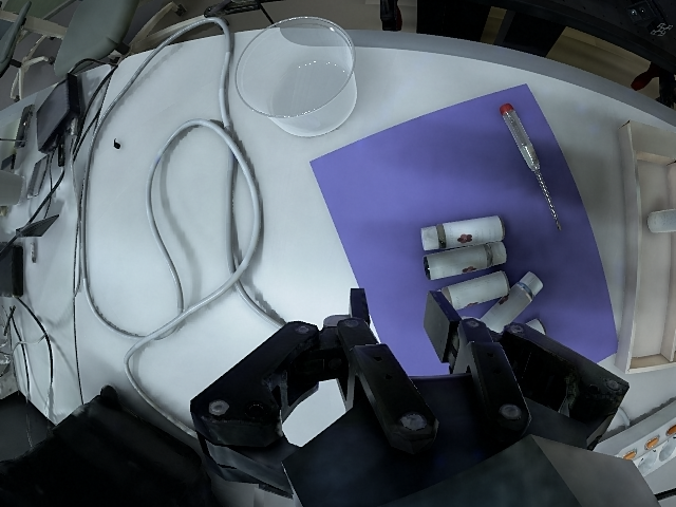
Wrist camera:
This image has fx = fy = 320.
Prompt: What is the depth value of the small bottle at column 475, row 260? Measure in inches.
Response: 10.7

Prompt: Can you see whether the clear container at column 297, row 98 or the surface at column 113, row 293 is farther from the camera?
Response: surface at column 113, row 293

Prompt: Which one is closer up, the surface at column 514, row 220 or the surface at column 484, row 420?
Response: surface at column 484, row 420

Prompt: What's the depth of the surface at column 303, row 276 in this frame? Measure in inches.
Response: 12.9

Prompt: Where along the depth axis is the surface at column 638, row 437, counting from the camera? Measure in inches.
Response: 8.5

